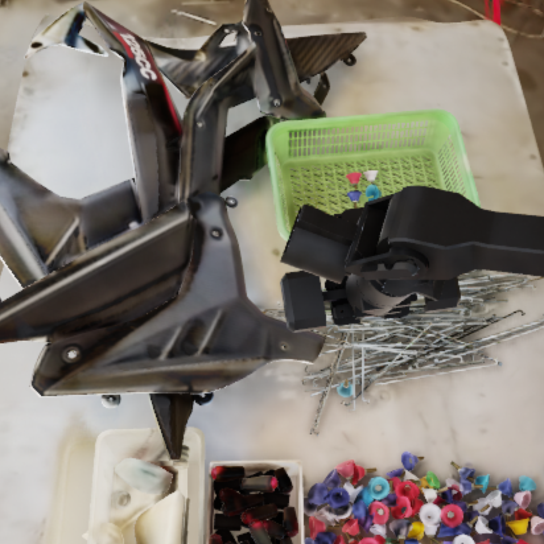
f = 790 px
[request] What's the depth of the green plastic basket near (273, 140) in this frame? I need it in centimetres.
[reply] 109.3 centimeters.
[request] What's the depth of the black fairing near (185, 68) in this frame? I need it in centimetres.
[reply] 113.5 centimeters.
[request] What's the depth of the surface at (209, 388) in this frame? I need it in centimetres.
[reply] 88.3 centimeters.
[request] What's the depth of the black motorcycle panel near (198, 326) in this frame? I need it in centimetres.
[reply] 89.8 centimeters.
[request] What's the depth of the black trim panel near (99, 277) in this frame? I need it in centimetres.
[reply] 89.2 centimeters.
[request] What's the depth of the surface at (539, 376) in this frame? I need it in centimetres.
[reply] 98.2 centimeters.
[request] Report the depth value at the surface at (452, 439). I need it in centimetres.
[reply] 93.9 centimeters.
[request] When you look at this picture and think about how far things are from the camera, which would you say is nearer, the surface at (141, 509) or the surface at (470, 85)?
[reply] The surface at (141, 509).
